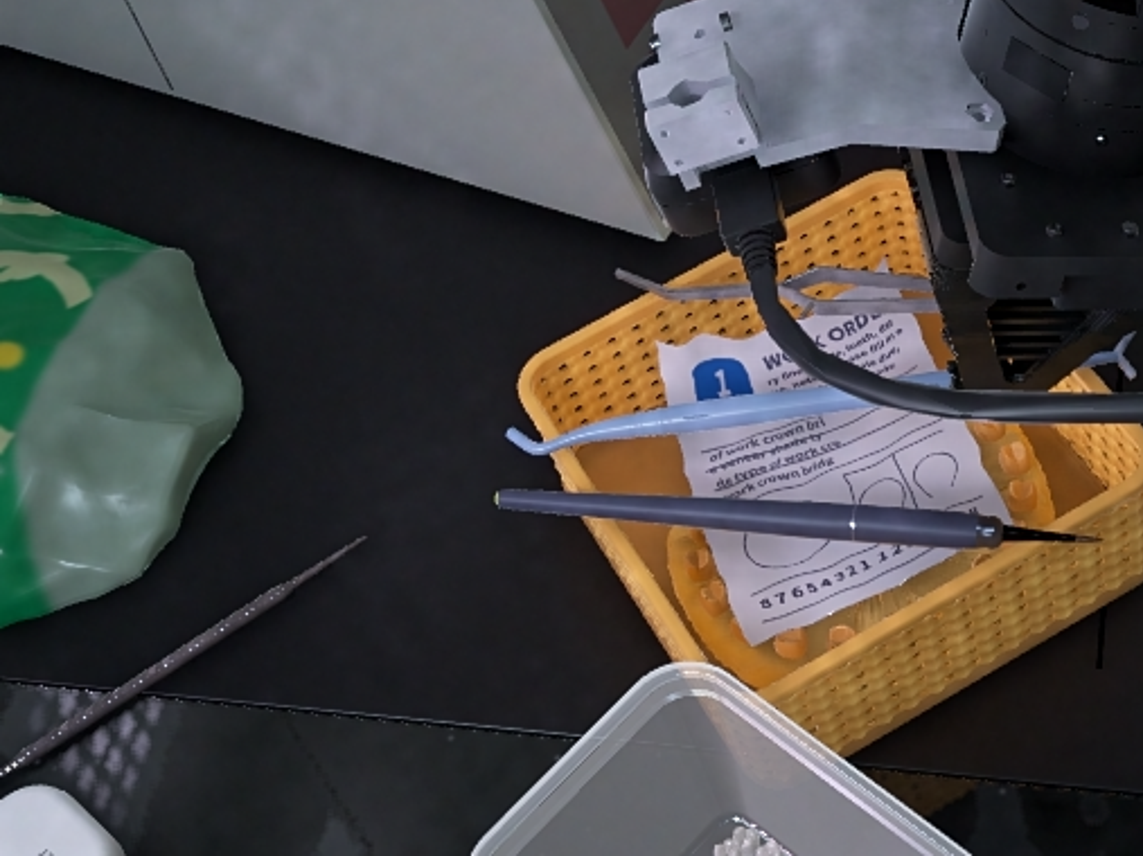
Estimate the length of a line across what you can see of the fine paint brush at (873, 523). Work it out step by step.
Actual span ~ 15.5 cm
Opposite edges: (496, 497), (1100, 540)
Span in pixels = sqrt((1100 - 496)**2 + (540 - 497)**2) = 606 px
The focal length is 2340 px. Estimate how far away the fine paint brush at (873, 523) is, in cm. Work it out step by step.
Depth = focal length * actual span / span in pixels = 2340 * 15.5 / 606 = 59.9 cm
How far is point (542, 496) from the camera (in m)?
0.605
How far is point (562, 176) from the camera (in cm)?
71.5
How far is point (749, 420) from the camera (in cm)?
61.2
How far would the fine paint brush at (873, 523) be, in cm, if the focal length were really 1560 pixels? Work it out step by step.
Depth = focal length * actual span / span in pixels = 1560 * 15.5 / 606 = 39.9 cm
